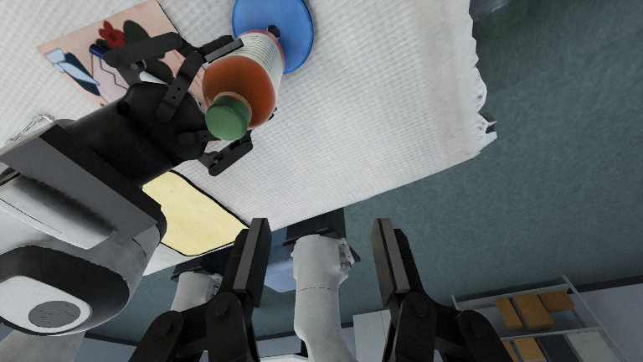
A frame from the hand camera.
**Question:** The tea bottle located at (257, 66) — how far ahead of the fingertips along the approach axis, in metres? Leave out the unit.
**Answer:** 0.139

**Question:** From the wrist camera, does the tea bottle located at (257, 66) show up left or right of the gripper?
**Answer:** left

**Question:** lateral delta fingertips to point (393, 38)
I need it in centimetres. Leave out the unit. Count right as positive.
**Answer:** +9.8

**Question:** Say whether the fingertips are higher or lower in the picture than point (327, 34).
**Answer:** Lower

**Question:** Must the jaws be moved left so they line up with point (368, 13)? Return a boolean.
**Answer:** False

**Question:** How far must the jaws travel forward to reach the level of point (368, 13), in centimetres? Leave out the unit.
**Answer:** 29.1

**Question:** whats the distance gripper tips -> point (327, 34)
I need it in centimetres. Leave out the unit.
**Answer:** 29.3

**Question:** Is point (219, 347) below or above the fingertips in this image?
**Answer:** Below

